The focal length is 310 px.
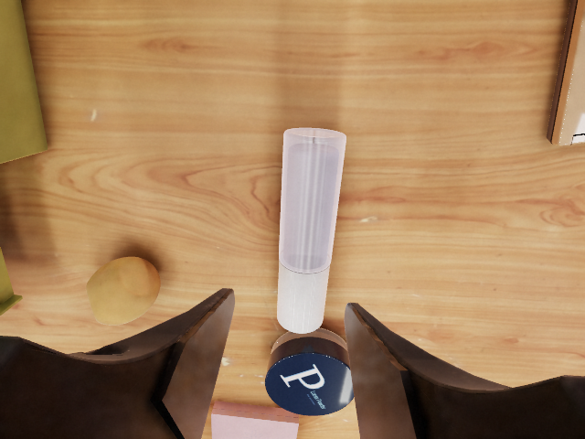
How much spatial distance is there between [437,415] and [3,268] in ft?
0.786

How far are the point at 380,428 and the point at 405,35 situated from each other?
0.528 feet

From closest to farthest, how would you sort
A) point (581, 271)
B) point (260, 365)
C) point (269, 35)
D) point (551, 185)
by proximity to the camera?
point (269, 35) → point (551, 185) → point (581, 271) → point (260, 365)

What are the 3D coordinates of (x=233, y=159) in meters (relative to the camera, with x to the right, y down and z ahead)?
(-0.033, -0.034, 0.175)

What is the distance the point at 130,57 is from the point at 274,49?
0.073 meters

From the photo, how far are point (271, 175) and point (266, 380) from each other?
0.140 meters

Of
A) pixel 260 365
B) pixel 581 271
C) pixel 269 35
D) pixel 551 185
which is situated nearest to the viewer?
pixel 269 35

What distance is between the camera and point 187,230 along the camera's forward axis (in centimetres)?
19.5

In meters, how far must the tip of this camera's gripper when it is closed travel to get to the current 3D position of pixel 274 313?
0.084

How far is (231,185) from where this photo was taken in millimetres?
181

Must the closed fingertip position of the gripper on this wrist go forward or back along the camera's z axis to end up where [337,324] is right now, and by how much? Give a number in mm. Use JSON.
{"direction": "forward", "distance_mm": 78}

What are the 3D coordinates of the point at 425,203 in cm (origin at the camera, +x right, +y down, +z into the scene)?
(7.8, -0.9, 17.9)

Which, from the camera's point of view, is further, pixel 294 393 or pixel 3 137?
pixel 294 393

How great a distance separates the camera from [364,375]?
4.42 inches

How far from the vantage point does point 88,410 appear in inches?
1.93

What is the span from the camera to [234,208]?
0.615 ft

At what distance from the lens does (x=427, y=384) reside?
2.71 inches

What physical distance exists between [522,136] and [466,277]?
90 millimetres

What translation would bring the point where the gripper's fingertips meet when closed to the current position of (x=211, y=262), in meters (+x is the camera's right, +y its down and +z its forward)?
(-0.053, -0.005, 0.061)

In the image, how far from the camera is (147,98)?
6.42 inches

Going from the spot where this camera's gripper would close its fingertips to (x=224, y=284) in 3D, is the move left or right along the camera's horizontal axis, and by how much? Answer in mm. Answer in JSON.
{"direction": "left", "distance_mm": 46}

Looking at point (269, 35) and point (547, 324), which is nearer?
point (269, 35)

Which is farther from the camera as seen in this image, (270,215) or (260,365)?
(260,365)

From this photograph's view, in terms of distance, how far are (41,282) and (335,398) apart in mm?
224

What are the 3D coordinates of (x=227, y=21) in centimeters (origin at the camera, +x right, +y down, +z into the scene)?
(-3.1, -9.4, 14.7)

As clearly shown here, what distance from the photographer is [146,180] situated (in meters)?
0.183

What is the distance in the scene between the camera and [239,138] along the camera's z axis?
169 millimetres
